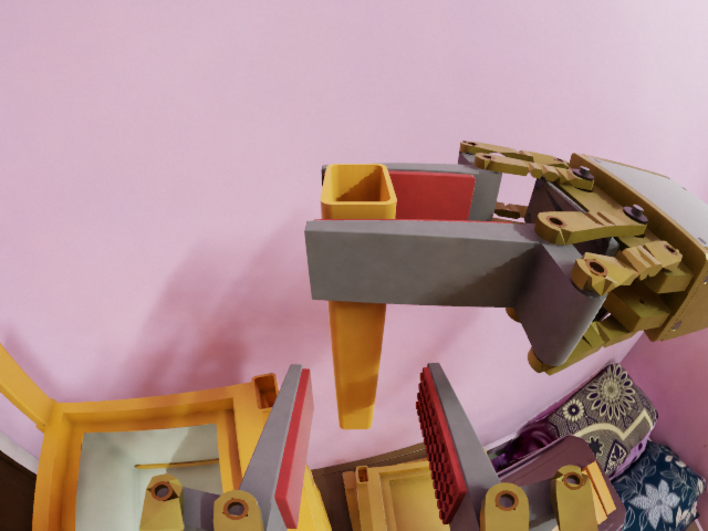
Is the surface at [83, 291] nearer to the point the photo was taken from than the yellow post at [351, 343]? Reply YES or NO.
NO
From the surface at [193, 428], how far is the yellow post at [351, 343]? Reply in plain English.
Roughly 28.1 cm.
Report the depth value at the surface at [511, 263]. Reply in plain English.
Around 7.5 cm.
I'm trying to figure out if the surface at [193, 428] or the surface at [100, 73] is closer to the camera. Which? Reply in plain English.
It's the surface at [100, 73].
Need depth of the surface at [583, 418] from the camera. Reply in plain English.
75.6 cm from the camera.
